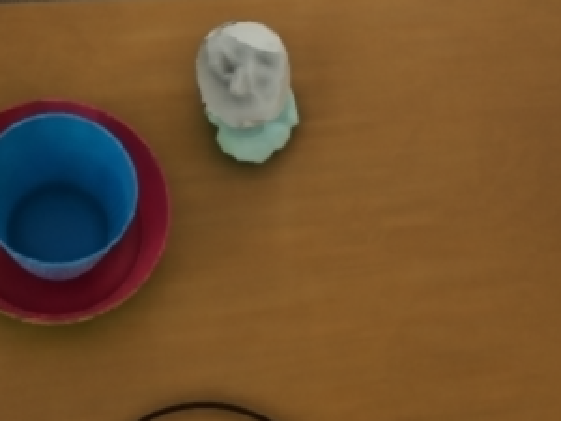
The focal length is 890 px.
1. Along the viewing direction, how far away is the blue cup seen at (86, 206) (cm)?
approximately 49.6cm
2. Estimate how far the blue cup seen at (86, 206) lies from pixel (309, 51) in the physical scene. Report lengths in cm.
approximately 17.7cm
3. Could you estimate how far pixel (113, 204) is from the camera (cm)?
approximately 47.5cm
